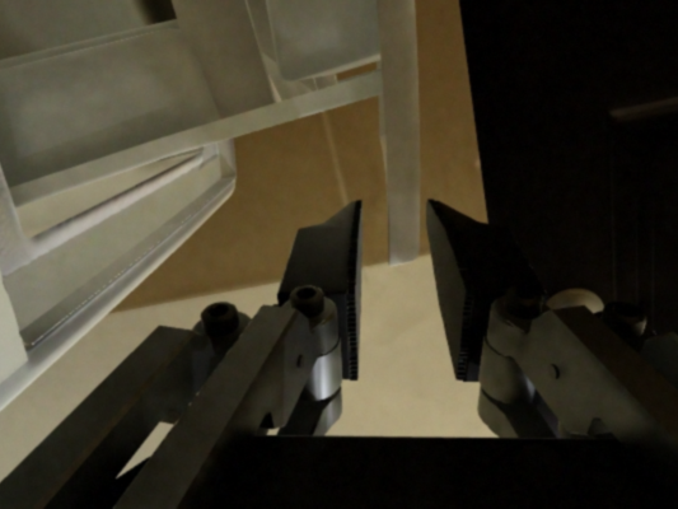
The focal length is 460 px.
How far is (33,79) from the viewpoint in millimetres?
118

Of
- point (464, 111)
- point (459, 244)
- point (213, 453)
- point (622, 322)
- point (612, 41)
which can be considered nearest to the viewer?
point (213, 453)

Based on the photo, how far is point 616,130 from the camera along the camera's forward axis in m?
0.477

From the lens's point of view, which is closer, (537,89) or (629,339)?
(629,339)

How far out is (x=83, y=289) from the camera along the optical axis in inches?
5.55

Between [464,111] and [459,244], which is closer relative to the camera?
[459,244]

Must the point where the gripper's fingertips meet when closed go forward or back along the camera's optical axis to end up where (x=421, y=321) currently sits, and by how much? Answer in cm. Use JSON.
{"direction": "forward", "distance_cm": 33.3}

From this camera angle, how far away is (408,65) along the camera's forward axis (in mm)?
75

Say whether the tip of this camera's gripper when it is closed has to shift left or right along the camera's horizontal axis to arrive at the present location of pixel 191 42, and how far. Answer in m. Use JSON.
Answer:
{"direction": "left", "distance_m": 0.052}

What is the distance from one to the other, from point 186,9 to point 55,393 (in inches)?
23.16

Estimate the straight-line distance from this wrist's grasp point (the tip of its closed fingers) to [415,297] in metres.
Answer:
0.333

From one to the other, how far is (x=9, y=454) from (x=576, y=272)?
29.70 inches

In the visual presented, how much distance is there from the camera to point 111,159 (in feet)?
0.369

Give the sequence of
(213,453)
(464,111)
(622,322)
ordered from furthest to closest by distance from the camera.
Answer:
(464,111) > (622,322) > (213,453)

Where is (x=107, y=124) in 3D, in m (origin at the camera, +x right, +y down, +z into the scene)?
(-0.058, -0.032, 0.116)

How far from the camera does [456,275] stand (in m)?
0.086

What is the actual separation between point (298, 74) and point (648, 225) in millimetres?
534

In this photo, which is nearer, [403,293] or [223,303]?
[223,303]

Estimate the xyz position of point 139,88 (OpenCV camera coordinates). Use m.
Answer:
(-0.048, -0.040, 0.113)

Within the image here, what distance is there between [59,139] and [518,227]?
1.599ft

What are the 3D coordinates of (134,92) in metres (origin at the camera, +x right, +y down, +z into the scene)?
(-0.050, -0.039, 0.113)

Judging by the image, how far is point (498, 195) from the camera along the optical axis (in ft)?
1.671

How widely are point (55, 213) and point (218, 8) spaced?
0.093m

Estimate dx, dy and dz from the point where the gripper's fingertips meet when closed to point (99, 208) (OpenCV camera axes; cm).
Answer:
(-9.5, -0.2, 1.8)

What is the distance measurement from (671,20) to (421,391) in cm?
43.7

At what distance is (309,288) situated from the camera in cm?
7.3

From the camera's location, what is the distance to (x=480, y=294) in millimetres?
77
